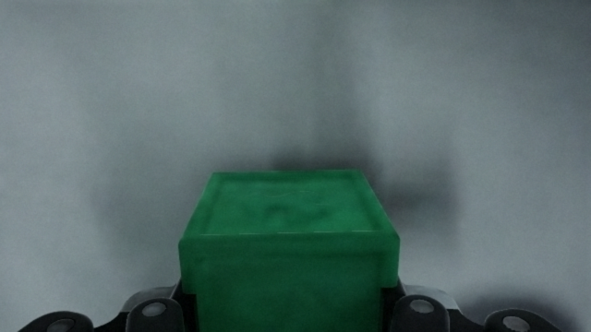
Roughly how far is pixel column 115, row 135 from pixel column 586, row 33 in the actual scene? about 18.0 cm
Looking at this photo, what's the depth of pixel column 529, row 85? about 16.2 cm
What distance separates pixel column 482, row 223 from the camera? about 18.0 cm
